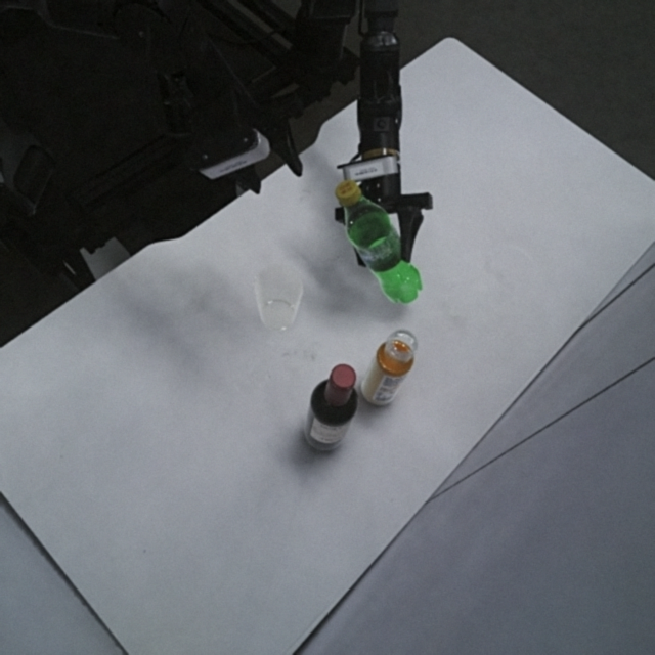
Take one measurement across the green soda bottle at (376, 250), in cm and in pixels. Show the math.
Actual span: about 6.1 cm
Edge pixels: (362, 259), (400, 236)
Span in pixels = sqrt((400 - 362)^2 + (259 - 236)^2) = 44 px
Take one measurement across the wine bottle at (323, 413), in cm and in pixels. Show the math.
Actual span: about 5.7 cm
Edge pixels: (308, 407), (350, 423)
Span in pixels = sqrt((350 - 308)^2 + (423 - 407)^2) = 45 px
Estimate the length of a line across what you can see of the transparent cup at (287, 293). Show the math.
Actual span: about 7.2 cm
Edge pixels: (257, 302), (304, 289)
Span in pixels = sqrt((304 - 257)^2 + (302 - 289)^2) = 49 px
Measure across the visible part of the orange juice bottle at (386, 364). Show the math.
Actual span: about 5.1 cm
Edge pixels: (373, 356), (406, 376)
Span in pixels = sqrt((406 - 373)^2 + (376 - 356)^2) = 39 px
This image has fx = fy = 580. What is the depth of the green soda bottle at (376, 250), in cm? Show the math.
Distance from the camera = focal length * actual span / span in pixels = 580 * 6.1 / 44 = 80.4 cm
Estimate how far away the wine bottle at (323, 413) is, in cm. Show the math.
Distance from the camera = focal length * actual span / span in pixels = 580 * 5.7 / 45 = 73.5 cm
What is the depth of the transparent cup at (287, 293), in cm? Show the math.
Distance from the camera = focal length * actual span / span in pixels = 580 * 7.2 / 49 = 85.2 cm
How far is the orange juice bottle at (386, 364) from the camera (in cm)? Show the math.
Distance from the camera = focal length * actual span / span in pixels = 580 * 5.1 / 39 = 75.8 cm
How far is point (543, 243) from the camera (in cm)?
104.1
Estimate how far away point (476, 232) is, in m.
1.037
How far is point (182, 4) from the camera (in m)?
0.523
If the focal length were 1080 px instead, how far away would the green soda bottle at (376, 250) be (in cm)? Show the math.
Distance from the camera = focal length * actual span / span in pixels = 1080 * 6.1 / 44 = 149.7 cm
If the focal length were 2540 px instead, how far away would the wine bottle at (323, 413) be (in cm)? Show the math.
Distance from the camera = focal length * actual span / span in pixels = 2540 * 5.7 / 45 = 321.7 cm
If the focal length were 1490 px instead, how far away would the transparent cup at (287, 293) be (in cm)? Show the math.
Distance from the camera = focal length * actual span / span in pixels = 1490 * 7.2 / 49 = 218.9 cm
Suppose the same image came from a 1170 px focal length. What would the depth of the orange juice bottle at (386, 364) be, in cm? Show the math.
Distance from the camera = focal length * actual span / span in pixels = 1170 * 5.1 / 39 = 153.0 cm
